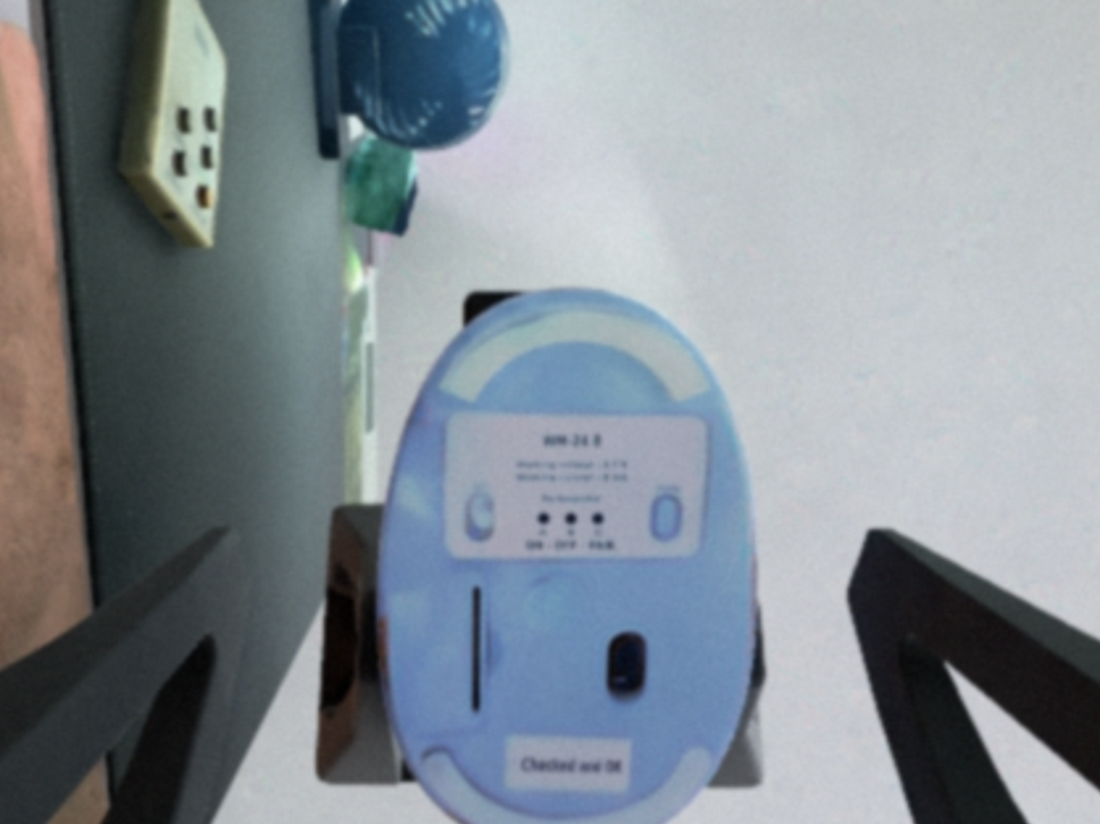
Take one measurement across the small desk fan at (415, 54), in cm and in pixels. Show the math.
True span ≈ 12.7 cm
Opposite edges: (310, 63), (510, 46)
Apparent span = √((510 − 310)² + (63 − 46)²) = 201 px
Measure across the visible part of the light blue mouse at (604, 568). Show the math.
True span ≈ 5.9 cm
Opposite edges: (379, 568), (757, 568)
Apparent span = 757 − 379 = 378 px
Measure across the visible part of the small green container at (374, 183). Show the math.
True span ≈ 6.1 cm
Opposite edges: (345, 176), (417, 194)
Apparent span = √((417 − 345)² + (194 − 176)²) = 74 px
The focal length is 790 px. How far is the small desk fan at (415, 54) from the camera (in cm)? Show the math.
Depth = focal length × true span / apparent span = 790 × 12.7 / 201 = 49.9 cm
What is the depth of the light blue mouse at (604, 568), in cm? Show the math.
Depth = focal length × true span / apparent span = 790 × 5.9 / 378 = 12.3 cm
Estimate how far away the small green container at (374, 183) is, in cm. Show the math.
Depth = focal length × true span / apparent span = 790 × 6.1 / 74 = 65.1 cm
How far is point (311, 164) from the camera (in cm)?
50.3
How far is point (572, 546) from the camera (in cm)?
12.3
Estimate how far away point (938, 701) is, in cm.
10.0
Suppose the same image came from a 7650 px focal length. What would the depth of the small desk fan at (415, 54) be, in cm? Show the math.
Depth = focal length × true span / apparent span = 7650 × 12.7 / 201 = 483.4 cm
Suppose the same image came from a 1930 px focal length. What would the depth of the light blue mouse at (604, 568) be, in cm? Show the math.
Depth = focal length × true span / apparent span = 1930 × 5.9 / 378 = 30.1 cm
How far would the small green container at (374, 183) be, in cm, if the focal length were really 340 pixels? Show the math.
Depth = focal length × true span / apparent span = 340 × 6.1 / 74 = 28.0 cm
